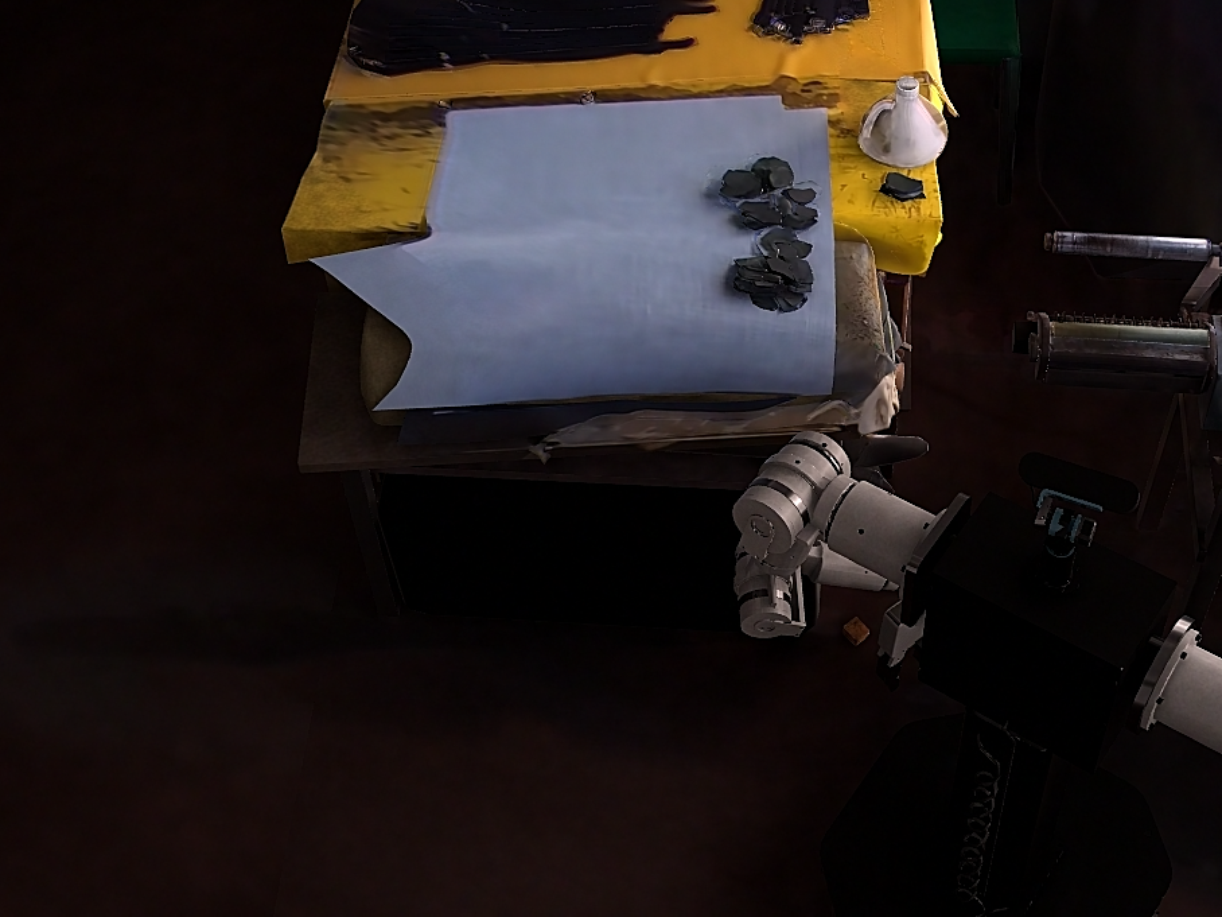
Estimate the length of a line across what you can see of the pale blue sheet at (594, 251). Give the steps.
Real size ≈ 95.2 cm
Opposite edges: (309, 261), (834, 243)
Size in pixels = sqrt((834 - 309)^2 + (261 - 243)^2) = 525 px
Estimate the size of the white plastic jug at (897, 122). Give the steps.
Real size ≈ 15.4 cm
Opposite edges: (876, 101), (934, 160)
Size in pixels = sqrt((934 - 876)^2 + (160 - 101)^2) = 83 px
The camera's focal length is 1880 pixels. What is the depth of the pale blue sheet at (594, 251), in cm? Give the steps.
Depth = focal length * real size / size in pixels = 1880 * 95.2 / 525 = 340.9 cm
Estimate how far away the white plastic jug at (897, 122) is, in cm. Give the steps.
Depth = focal length * real size / size in pixels = 1880 * 15.4 / 83 = 348.8 cm
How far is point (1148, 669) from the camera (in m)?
2.527
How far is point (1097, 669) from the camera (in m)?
2.496
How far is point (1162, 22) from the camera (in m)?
3.892
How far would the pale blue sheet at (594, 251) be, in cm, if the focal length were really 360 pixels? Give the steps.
Depth = focal length * real size / size in pixels = 360 * 95.2 / 525 = 65.3 cm
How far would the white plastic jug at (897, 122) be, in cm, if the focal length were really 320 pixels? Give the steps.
Depth = focal length * real size / size in pixels = 320 * 15.4 / 83 = 59.4 cm
